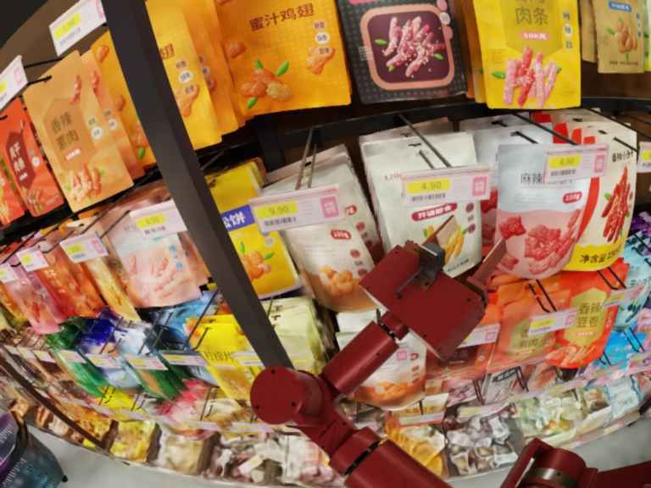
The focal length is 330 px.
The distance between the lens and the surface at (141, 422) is 47 in.
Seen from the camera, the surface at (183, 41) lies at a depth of 13 in.
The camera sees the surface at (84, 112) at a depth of 15 in.
